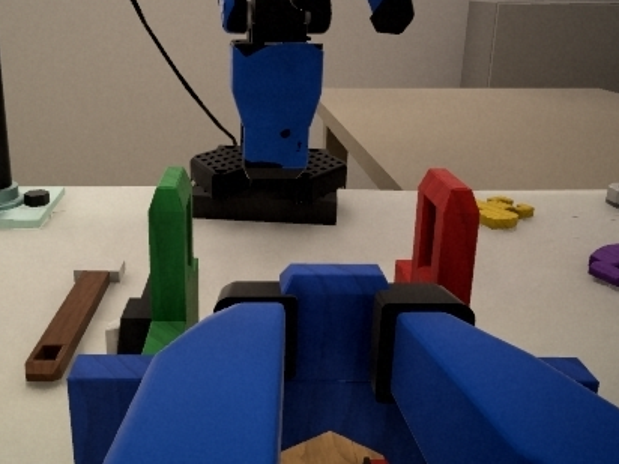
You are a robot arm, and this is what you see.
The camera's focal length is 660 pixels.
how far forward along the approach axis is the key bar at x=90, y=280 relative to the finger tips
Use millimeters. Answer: The key bar at x=90, y=280: 209 mm.
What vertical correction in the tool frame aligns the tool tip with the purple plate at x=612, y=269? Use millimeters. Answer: The up/down offset of the purple plate at x=612, y=269 from the tool axis, in gripper coordinates, is 95 mm down.
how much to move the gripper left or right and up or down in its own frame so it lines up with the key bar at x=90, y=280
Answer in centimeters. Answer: To line the gripper up with the key bar at x=90, y=280 in its own frame, it should move 8.0 cm left and 9.3 cm down.
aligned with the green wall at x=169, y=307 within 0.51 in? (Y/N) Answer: N.
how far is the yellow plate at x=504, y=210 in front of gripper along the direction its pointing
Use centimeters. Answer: About 32.3 cm along the axis.
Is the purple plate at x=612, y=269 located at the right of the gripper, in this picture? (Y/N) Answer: Y.
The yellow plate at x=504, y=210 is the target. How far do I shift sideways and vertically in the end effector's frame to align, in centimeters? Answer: The alignment correction needed for the yellow plate at x=504, y=210 in the gripper's own frame is 17.2 cm right and 9.7 cm down.
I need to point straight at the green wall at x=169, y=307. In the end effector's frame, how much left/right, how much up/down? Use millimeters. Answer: The gripper should go 20 mm left and 13 mm down.
